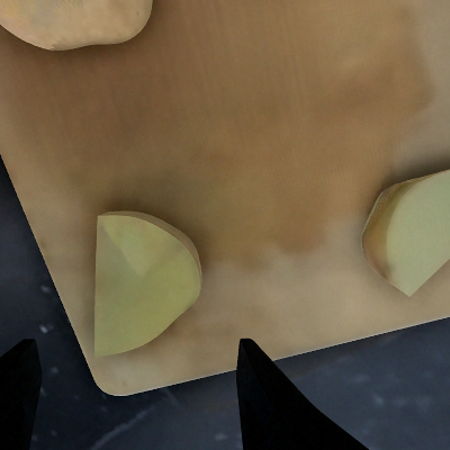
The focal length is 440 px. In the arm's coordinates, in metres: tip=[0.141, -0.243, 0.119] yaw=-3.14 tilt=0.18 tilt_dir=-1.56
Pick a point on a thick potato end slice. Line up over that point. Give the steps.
Thick potato end slice: pixel (407, 259)
Where the gripper would land: (146, 285)
Offset right in the image ≈ 0.085 m
Offset up in the image ≈ 0.013 m
Image right, in the arm's axes = (cos(yaw), sin(yaw)) = (cos(-3.14), sin(-3.14)) = (-1.000, -0.002)
Image up, in the arm's axes = (-sin(yaw), cos(yaw)) = (0.002, -1.000)
Move = offset right × image right + offset up × image up = 0.085 × (-1.000, -0.002) + 0.013 × (0.002, -1.000) = (-0.085, -0.013) m
Target = tip + move = (0.141, -0.243) + (-0.085, -0.013) = (0.056, -0.256) m
Distance to move = √((-0.085)² + (-0.013)²) = 0.086 m
Lined up to begin with (within 0.02 m)? 0.086 ≥ 0.02, so no
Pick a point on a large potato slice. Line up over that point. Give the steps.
Large potato slice: pixel (140, 271)
Where the gripper would land: (146, 285)
Offset right in the image ≈ -0.003 m
Offset up in the image ≈ 0.005 m
Image right, in the arm's axes = (cos(yaw), sin(yaw)) = (cos(-3.14), sin(-3.14)) = (-1.000, -0.002)
Image up, in the arm's axes = (-sin(yaw), cos(yaw)) = (0.002, -1.000)
Move = offset right × image right + offset up × image up = -0.003 × (-1.000, -0.002) + 0.005 × (0.002, -1.000) = (0.003, -0.005) m
Target = tip + move = (0.141, -0.243) + (0.003, -0.005) = (0.144, -0.248) m
Distance to move = √(0.003² + (-0.005)²) = 0.006 m
Lined up to begin with (within 0.02 m)? 0.006 < 0.02, so yes
